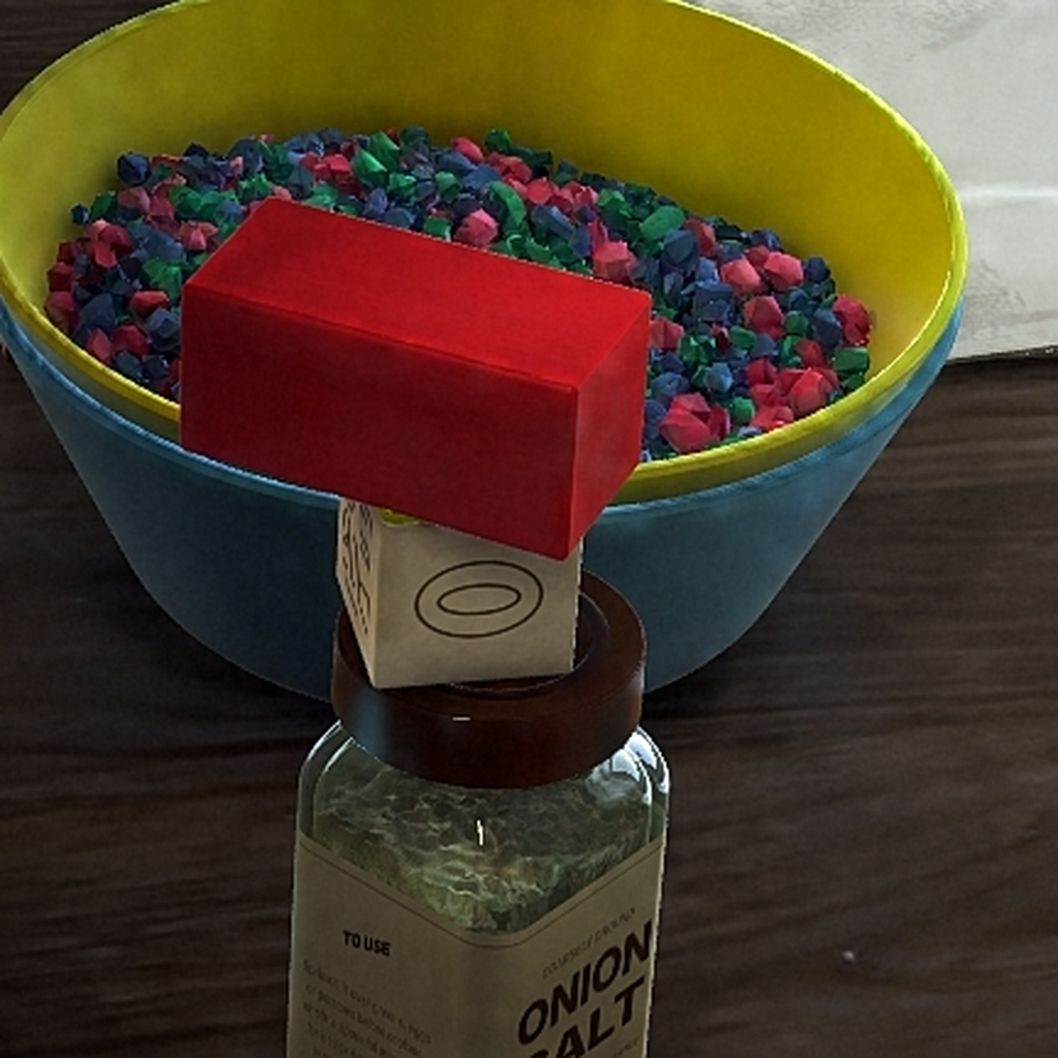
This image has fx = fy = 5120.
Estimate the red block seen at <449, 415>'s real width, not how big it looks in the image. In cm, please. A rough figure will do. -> about 4 cm
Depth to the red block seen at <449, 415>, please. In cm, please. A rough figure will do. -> about 70 cm
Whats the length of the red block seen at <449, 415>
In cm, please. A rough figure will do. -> about 7 cm
